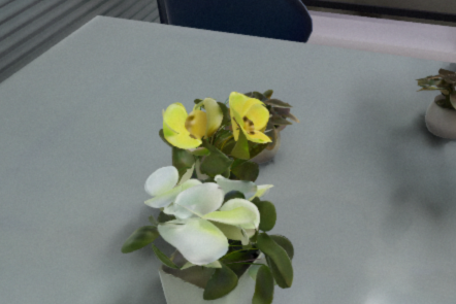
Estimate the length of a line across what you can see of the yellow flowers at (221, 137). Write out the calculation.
Actual size ≈ 10.1 cm
Edge pixels: (163, 140), (268, 136)
Size in the image = √((268 − 163)² + (140 − 136)²) = 105 px
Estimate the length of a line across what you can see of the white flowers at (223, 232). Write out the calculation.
Actual size ≈ 11.0 cm
Edge pixels: (160, 278), (268, 201)
Size in the image = √((268 − 160)² + (278 − 201)²) = 133 px
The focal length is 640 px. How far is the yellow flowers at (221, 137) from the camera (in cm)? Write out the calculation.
Depth = focal length × actual size ÷ size in the image = 640 × 10.1 ÷ 105 = 61.6 cm
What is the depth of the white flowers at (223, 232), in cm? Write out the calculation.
Depth = focal length × actual size ÷ size in the image = 640 × 11.0 ÷ 133 = 52.9 cm
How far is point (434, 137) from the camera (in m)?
0.828
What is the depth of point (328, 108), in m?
0.892
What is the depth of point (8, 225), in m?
0.688
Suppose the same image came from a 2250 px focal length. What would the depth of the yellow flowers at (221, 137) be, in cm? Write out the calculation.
Depth = focal length × actual size ÷ size in the image = 2250 × 10.1 ÷ 105 = 216.4 cm
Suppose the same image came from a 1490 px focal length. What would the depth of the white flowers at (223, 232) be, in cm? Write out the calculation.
Depth = focal length × actual size ÷ size in the image = 1490 × 11.0 ÷ 133 = 123.2 cm
